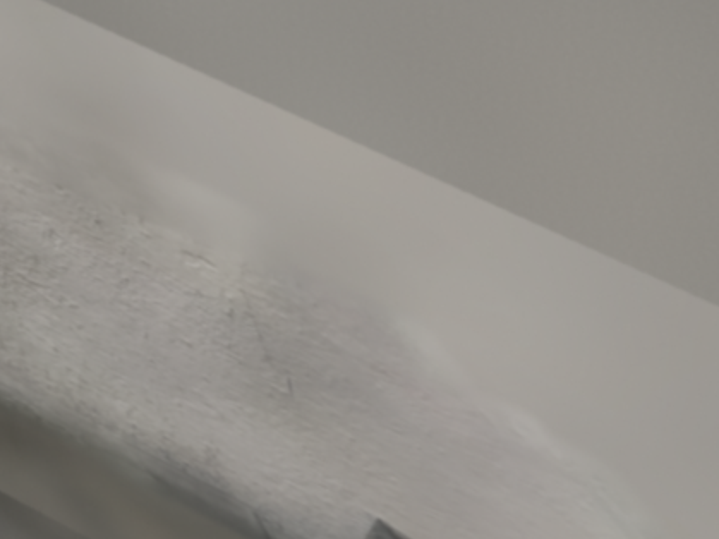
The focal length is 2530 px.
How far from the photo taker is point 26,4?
2.281 meters

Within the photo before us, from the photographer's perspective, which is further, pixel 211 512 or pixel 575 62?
pixel 211 512

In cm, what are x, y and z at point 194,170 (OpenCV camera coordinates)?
(-15.2, -9.1, 232.8)

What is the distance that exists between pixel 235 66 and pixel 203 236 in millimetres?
270

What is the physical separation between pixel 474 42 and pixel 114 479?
1.057 meters

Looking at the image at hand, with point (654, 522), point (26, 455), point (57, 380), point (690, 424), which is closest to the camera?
point (690, 424)

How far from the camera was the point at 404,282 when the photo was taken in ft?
7.457

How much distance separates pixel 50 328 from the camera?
8.860 feet

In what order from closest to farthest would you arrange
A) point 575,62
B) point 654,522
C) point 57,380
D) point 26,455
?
point 575,62 < point 654,522 < point 57,380 < point 26,455

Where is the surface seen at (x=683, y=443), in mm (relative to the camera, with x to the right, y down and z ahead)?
(284, 152, 2217)

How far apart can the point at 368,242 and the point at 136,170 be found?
260mm

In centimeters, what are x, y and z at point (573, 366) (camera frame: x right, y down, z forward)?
(18.8, 8.5, 222.4)

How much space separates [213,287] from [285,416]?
180 millimetres

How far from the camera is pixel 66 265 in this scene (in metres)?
2.584

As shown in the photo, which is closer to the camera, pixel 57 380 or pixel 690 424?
pixel 690 424

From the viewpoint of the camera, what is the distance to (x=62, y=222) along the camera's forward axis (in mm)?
2525

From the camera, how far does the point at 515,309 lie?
2.210 meters

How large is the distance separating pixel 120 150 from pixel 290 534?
564 mm

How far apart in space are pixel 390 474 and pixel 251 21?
597 mm

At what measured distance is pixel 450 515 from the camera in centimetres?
252.6

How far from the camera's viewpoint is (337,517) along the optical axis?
2656mm

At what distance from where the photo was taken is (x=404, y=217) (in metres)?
2.201

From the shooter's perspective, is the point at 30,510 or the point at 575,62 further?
the point at 30,510
